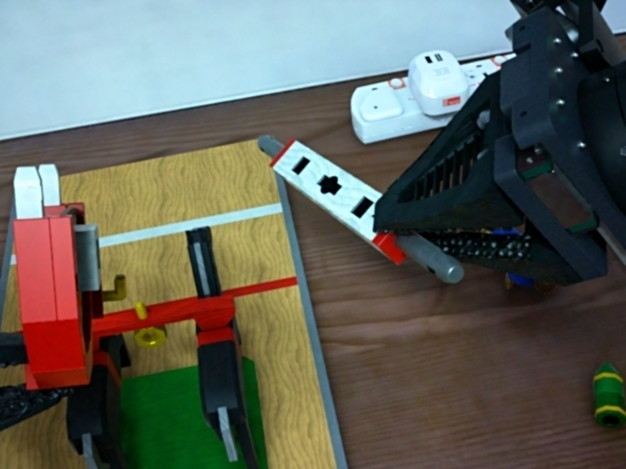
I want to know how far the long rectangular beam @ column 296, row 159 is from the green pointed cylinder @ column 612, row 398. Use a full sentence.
Taking depth into account, the long rectangular beam @ column 296, row 159 and the green pointed cylinder @ column 612, row 398 are 26.9 centimetres apart.
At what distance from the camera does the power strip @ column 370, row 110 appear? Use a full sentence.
In this image, the depth of the power strip @ column 370, row 110 is roughly 75.6 centimetres.
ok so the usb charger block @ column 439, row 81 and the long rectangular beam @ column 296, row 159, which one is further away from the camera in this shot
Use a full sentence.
In this photo, of the usb charger block @ column 439, row 81 and the long rectangular beam @ column 296, row 159, the more distant one is the usb charger block.
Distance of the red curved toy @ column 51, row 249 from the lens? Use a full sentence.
The z-distance from the camera to the red curved toy @ column 51, row 249 is 26.2 centimetres.
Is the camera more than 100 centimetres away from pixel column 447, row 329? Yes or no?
no
